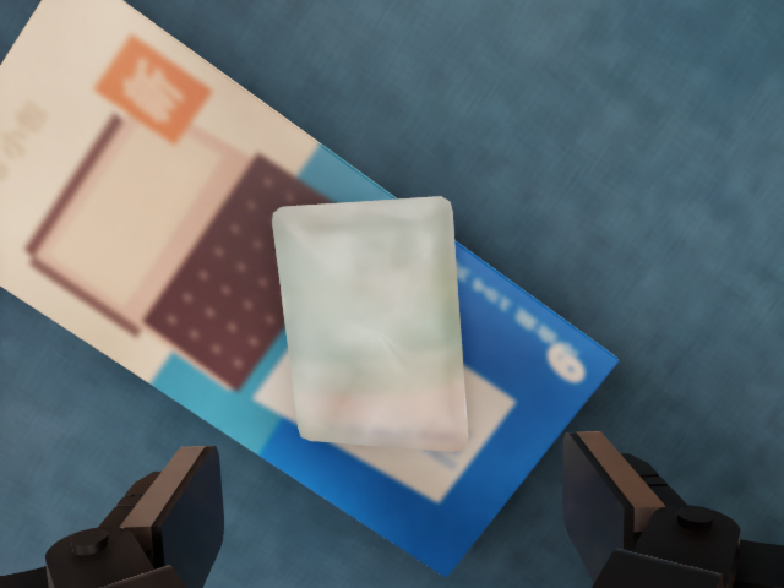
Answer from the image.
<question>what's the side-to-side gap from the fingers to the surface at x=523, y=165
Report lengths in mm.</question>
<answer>Best guess: 52 millimetres to the right.</answer>
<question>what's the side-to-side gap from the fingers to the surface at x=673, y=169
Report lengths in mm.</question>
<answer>Best guess: 109 millimetres to the right.</answer>
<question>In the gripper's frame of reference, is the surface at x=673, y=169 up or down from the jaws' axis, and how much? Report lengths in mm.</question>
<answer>The gripper should go 66 millimetres up.</answer>
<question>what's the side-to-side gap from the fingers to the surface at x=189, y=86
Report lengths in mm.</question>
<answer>Best guess: 61 millimetres to the left.</answer>
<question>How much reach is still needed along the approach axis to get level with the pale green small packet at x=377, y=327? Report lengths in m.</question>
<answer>Something like 0.077 metres.</answer>
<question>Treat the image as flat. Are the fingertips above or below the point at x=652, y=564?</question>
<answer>In the image, the fingertips are above the point at x=652, y=564.</answer>
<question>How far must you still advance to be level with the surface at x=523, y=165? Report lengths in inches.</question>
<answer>Roughly 5.2 inches ahead of the tips.</answer>
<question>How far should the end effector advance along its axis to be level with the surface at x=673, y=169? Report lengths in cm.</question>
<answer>Estimated 13.3 centimetres.</answer>
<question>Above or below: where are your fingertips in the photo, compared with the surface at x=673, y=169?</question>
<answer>The fingertips appear below the surface at x=673, y=169 in the photo.</answer>
